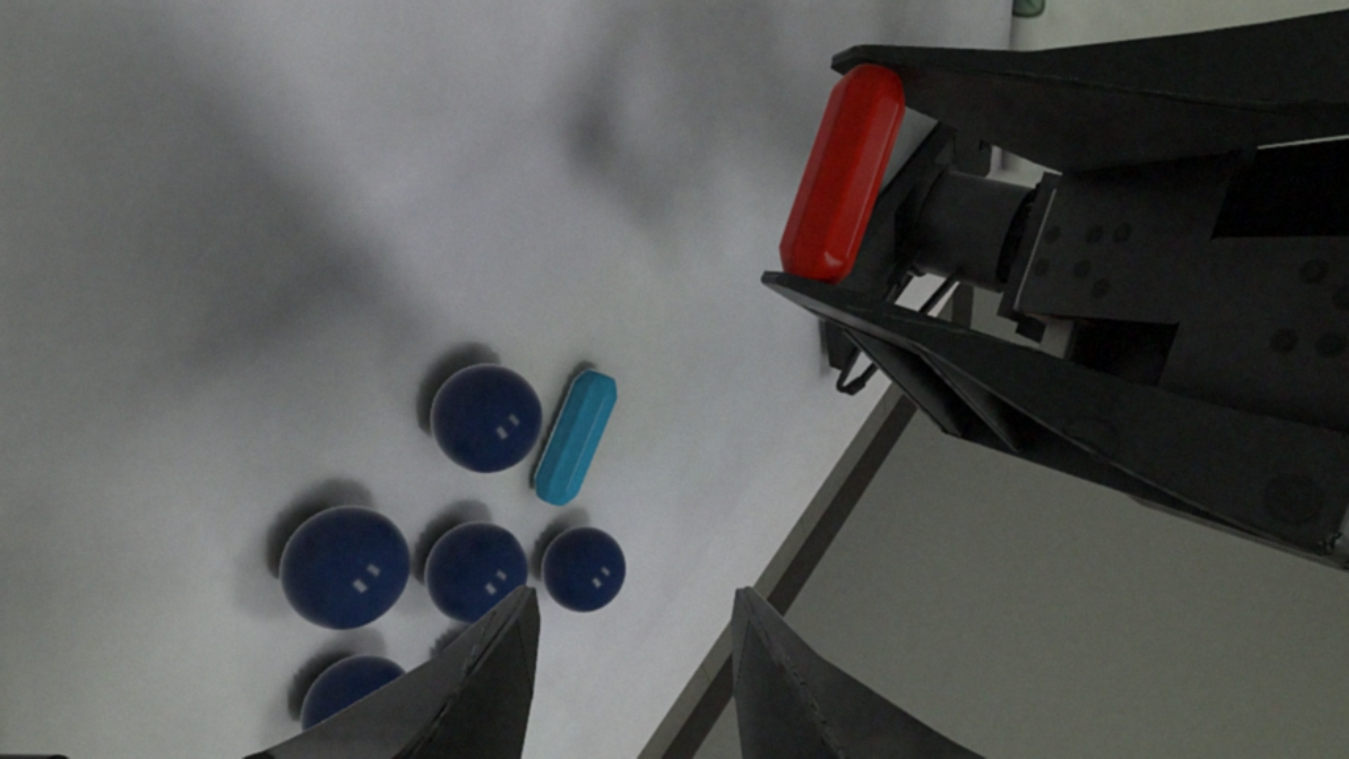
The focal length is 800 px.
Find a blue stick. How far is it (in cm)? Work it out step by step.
Pixel: (589, 426)
Endpoints: (548, 503), (601, 373)
Apparent span = sqrt((601 - 548)^2 + (503 - 373)^2) = 140 px
Actual span ≈ 5.2 cm
Distance = focal length * actual span / apparent span = 800 * 5.2 / 140 = 29.7 cm
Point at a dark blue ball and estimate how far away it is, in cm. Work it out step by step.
Pixel: (499, 405)
Endpoints: (431, 418), (542, 418)
Apparent span = 542 - 431 = 111 px
Actual span ≈ 3.3 cm
Distance = focal length * actual span / apparent span = 800 * 3.3 / 111 = 23.8 cm
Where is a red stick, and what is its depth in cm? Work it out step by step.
Pixel: (864, 146)
Endpoints: (808, 277), (880, 66)
Apparent span = sqrt((880 - 808)^2 + (277 - 66)^2) = 223 px
Actual span ≈ 5.1 cm
Distance = focal length * actual span / apparent span = 800 * 5.1 / 223 = 18.3 cm
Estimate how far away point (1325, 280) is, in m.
0.156
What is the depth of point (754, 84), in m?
0.331
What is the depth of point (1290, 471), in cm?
14.0
